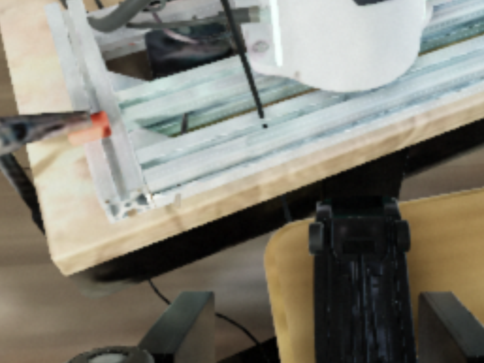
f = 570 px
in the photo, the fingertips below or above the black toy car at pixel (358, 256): Below.
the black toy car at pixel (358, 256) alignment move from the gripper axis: Right by 0.5 in / up by 0.4 in.
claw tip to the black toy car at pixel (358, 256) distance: 1.3 in.
